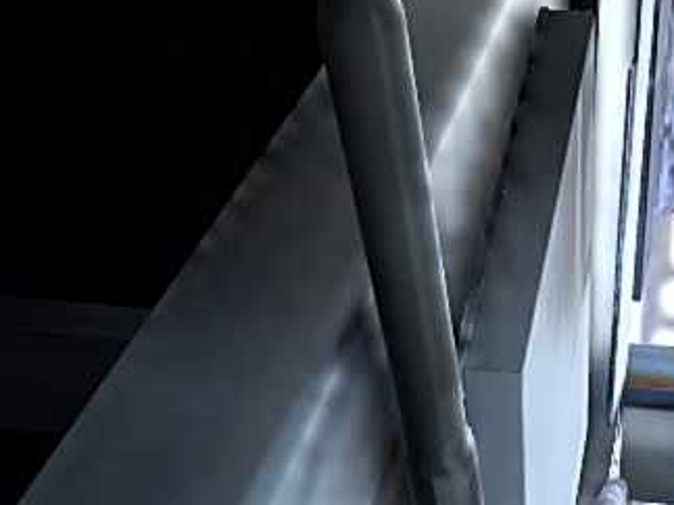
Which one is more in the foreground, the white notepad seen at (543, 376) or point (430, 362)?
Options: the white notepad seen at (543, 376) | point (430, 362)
point (430, 362)
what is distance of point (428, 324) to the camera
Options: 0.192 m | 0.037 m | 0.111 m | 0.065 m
0.192 m
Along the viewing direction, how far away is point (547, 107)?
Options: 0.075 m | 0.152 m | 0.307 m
0.307 m
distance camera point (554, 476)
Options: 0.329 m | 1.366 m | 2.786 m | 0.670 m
0.329 m
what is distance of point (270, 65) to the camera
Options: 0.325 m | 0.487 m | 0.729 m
0.729 m
